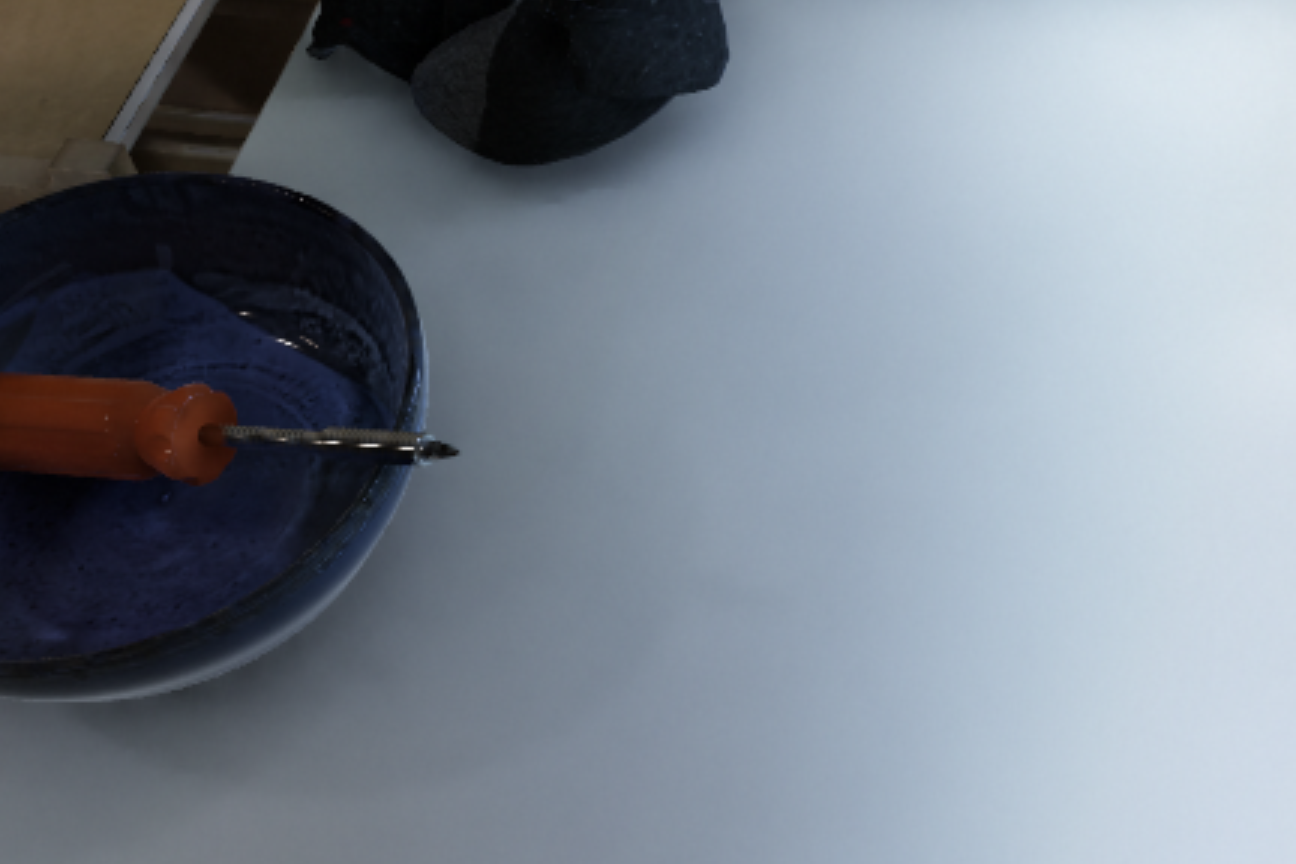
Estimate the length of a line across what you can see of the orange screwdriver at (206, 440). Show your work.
Physical size ≈ 2.8 cm
Opposite edges: (203, 485), (210, 390)
Size in the image = sqrt((210 - 203)^2 + (485 - 390)^2) = 95 px
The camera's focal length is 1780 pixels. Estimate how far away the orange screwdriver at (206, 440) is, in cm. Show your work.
Distance from the camera = focal length * physical size / size in the image = 1780 * 2.8 / 95 = 52.5 cm
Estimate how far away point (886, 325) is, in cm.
62.1
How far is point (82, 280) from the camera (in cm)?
59.1
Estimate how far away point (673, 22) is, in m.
0.644
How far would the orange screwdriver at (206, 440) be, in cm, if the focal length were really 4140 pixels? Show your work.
Distance from the camera = focal length * physical size / size in the image = 4140 * 2.8 / 95 = 122.0 cm
